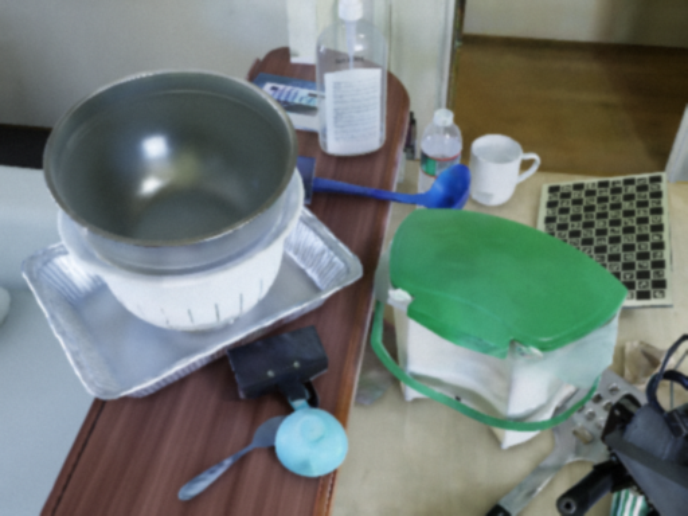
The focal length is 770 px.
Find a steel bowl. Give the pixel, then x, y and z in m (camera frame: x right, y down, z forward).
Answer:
(207,155), at (-0.165, -0.124, 0.928)

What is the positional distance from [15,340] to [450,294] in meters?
1.23

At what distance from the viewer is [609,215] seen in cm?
121.6

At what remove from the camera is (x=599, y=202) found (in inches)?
49.10

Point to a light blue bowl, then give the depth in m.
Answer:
(323, 440), 0.763 m

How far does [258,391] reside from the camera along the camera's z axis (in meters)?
0.83

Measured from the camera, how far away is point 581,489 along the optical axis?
81.2 cm

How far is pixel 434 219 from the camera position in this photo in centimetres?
95.1

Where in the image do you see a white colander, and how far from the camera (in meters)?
[206,300], 0.807 meters

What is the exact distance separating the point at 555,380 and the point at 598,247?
1.215ft

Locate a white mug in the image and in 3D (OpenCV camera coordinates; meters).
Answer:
[500,149], at (0.265, -0.183, 1.296)

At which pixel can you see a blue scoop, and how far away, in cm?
[449, 180], 109.3 cm

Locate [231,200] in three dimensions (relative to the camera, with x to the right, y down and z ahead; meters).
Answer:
(-0.135, -0.069, 0.922)

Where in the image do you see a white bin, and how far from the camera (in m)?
(483, 292), 0.835 m

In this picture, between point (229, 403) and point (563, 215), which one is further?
point (563, 215)

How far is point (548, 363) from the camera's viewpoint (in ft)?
2.70

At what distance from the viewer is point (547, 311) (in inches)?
32.32

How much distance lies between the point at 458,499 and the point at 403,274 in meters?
0.29

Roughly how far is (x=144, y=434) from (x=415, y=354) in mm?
331

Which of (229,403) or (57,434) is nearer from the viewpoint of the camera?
(229,403)

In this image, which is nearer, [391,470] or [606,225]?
[391,470]

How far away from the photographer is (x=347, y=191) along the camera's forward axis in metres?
1.07

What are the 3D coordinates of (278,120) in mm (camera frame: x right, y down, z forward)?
(-71, -150, 835)
